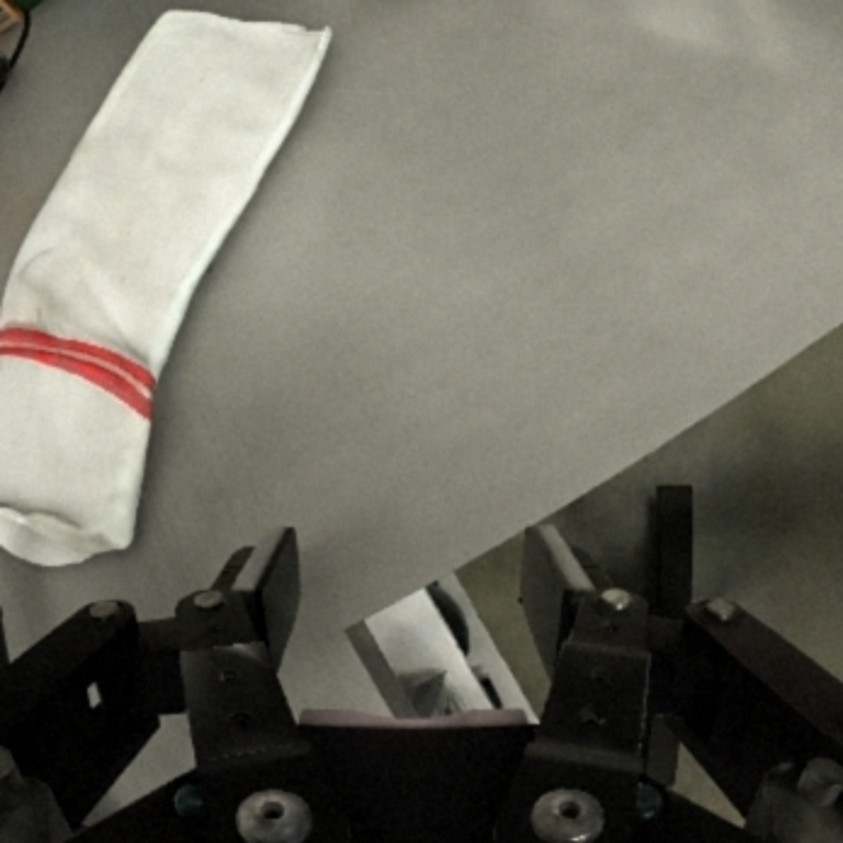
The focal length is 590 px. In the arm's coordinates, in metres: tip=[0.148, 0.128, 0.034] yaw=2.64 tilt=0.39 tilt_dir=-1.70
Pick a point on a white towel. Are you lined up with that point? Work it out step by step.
White towel: pixel (115, 207)
Spot straight below the gripper: (444, 540)
Offset right in the picture ≈ -0.185 m
Offset up in the picture ≈ 0.182 m
Picture right, in the arm's axes = (cos(yaw), sin(yaw)) = (cos(2.64), sin(2.64)) = (-0.877, 0.481)
Picture up, in the arm's axes = (-sin(yaw), cos(yaw)) = (-0.481, -0.877)
Move = offset right × picture right + offset up × picture up = -0.185 × (-0.877, 0.481) + 0.182 × (-0.481, -0.877) = (0.075, -0.249) m
Goal = tip + move = (0.148, 0.128) + (0.075, -0.249) = (0.223, -0.121) m
Length of the move = √(0.075² + (-0.249)²) = 0.260 m
Lined up (within 0.02 m)? 0.260 ≥ 0.02, so no
